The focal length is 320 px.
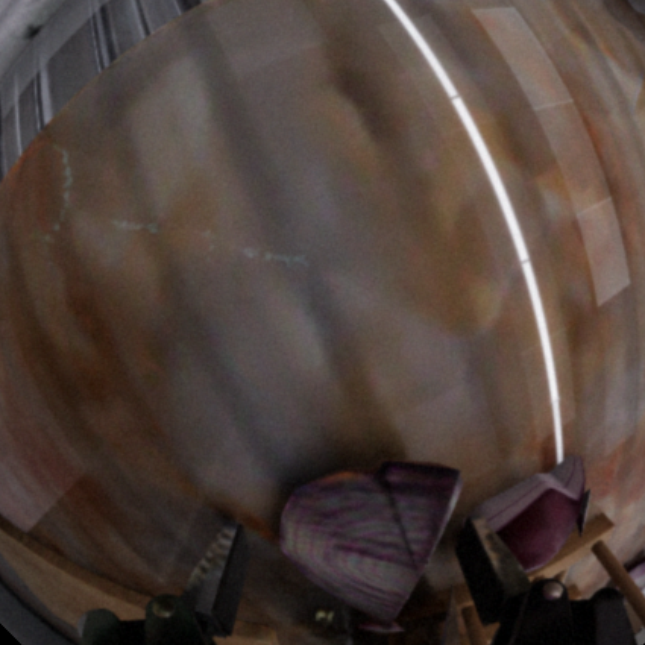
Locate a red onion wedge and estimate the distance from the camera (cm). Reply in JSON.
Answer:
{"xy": [386, 512], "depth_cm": 8.1}

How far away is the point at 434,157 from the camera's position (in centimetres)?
8.4

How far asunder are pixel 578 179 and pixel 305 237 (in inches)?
4.07

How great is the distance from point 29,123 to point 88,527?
22.2 cm

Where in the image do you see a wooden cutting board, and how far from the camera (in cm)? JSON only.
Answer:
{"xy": [132, 603], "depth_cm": 13.4}

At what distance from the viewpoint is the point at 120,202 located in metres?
0.09

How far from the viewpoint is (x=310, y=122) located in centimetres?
8.3

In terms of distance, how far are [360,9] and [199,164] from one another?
0.259ft

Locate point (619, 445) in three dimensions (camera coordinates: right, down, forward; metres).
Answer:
(0.157, 0.070, 0.108)

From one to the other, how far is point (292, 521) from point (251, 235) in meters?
0.10

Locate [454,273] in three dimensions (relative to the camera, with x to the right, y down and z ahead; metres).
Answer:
(0.041, -0.015, 0.092)

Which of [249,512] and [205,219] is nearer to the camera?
[205,219]

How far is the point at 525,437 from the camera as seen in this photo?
0.10 meters

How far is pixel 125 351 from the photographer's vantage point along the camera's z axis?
3.99 inches

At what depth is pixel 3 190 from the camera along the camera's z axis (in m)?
0.09

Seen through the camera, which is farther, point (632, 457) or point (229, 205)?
point (632, 457)

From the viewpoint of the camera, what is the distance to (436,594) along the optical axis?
129mm

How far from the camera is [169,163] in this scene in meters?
0.09
